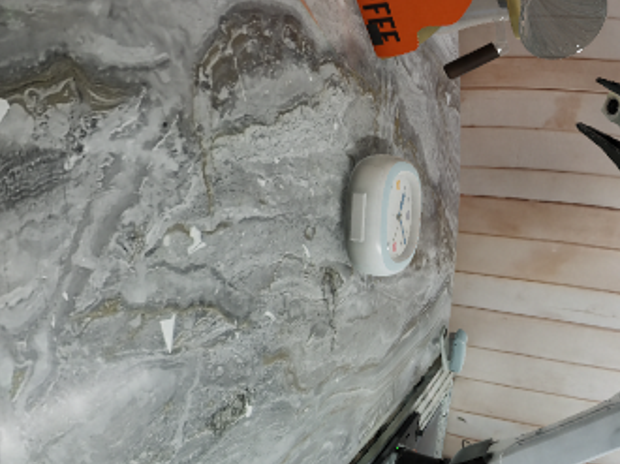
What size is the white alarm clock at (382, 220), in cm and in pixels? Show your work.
Physical size ≈ 9.9 cm
Opposite edges: (382, 154), (382, 275)
Apparent size = 275 - 154 = 121 px
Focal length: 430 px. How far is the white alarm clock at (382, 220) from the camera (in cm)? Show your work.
Depth = focal length * physical size / apparent size = 430 * 9.9 / 121 = 35.2 cm
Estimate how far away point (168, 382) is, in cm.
20.8
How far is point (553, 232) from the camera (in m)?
0.638
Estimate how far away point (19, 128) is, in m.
0.127
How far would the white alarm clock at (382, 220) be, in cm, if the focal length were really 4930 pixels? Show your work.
Depth = focal length * physical size / apparent size = 4930 * 9.9 / 121 = 403.4 cm
